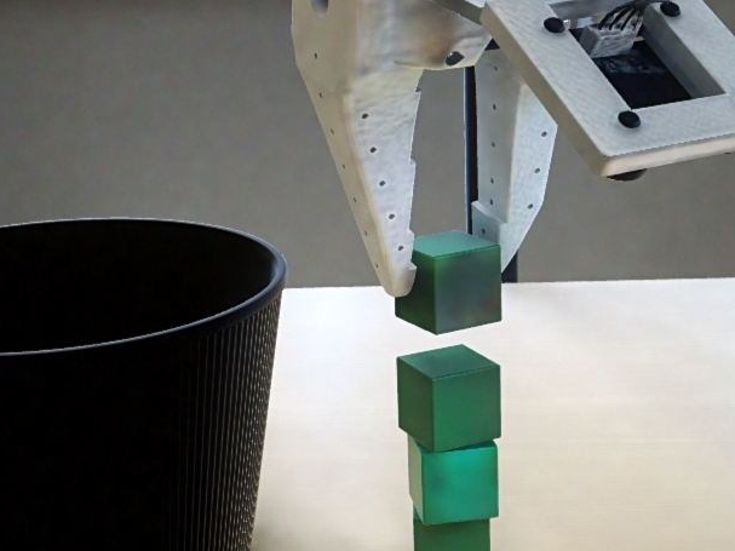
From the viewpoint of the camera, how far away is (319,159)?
128.9 centimetres

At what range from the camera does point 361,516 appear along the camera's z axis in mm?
446

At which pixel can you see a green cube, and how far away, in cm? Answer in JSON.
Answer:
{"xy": [448, 270], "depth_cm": 37.2}

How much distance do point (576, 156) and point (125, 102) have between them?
1.266 feet

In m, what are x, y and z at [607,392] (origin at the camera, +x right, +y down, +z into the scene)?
(0.085, 0.042, 0.536)

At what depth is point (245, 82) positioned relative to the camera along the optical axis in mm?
1271

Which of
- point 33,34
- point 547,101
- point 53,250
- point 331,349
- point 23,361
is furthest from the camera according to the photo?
point 33,34

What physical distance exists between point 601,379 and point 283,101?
2.510ft

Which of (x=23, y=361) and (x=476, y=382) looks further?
(x=476, y=382)

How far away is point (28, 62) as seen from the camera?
1268 mm

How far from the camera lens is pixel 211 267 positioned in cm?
44.8

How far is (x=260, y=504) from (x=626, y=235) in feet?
2.927

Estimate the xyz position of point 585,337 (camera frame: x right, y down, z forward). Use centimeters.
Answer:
(8.6, 2.4, 59.5)

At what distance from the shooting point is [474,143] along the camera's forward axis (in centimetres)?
65.7

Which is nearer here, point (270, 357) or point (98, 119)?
point (270, 357)

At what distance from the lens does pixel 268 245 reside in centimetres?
42.5

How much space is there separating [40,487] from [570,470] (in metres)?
0.183

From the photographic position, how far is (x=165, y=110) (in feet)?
4.194
